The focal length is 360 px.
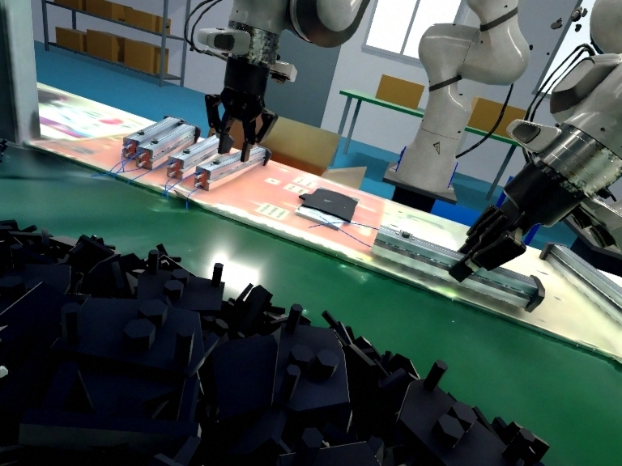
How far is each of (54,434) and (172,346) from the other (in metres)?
0.042

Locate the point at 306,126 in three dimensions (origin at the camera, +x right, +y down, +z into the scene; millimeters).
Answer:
(-16, -393, 1337)

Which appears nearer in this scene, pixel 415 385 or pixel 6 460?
pixel 6 460

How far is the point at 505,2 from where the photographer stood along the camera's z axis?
747mm

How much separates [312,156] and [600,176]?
980mm

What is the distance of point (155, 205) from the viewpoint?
0.538m

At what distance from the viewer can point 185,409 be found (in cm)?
12.1

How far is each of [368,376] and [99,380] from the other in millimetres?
128

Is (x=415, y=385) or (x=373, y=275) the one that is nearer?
(x=415, y=385)

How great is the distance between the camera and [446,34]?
33.36 inches

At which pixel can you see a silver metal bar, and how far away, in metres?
[216, 175], 0.622 metres

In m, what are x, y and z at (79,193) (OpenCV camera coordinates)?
(-0.329, -0.056, 0.515)

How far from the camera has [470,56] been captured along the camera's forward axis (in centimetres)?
83.1

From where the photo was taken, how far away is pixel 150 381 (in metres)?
0.127

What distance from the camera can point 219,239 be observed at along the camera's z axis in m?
0.499

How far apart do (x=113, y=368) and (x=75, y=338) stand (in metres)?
0.017

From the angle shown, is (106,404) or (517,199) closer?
(106,404)

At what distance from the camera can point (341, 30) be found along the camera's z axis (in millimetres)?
530
